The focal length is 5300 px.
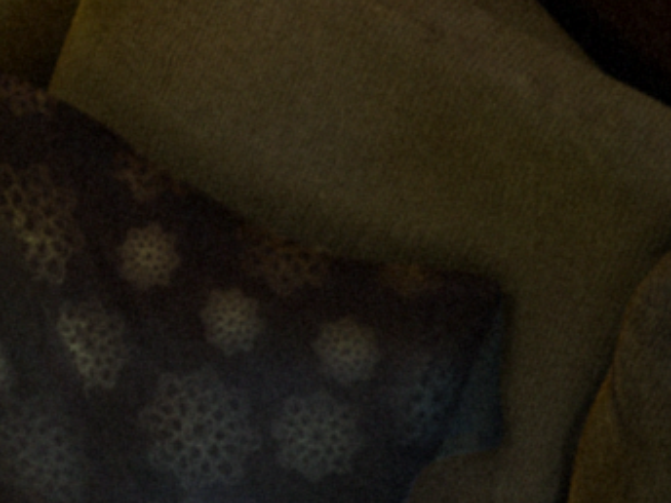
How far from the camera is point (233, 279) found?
4.465 meters

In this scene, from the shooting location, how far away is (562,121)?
14.507 ft

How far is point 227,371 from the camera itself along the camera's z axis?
4460 mm

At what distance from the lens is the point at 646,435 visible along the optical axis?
441.3cm

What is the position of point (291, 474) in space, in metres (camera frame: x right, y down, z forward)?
(-0.037, 0.188, 4.471)

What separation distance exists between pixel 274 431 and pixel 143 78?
34.0 centimetres

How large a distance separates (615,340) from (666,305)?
0.421 feet

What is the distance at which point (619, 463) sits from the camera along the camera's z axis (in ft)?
14.599

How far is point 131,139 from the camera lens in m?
4.601

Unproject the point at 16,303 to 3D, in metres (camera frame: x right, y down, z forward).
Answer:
(-0.271, 0.044, 4.511)

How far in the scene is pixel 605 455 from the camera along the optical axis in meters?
4.466

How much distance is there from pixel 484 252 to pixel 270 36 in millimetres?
259

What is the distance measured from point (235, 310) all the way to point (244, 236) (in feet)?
0.216

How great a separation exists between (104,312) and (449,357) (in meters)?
0.294

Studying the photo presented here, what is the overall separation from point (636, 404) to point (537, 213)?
0.186m

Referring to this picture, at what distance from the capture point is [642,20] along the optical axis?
484.4 centimetres

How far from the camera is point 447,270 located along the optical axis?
4.472 m

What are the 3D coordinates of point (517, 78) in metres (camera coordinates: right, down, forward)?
(0.153, -0.144, 4.435)
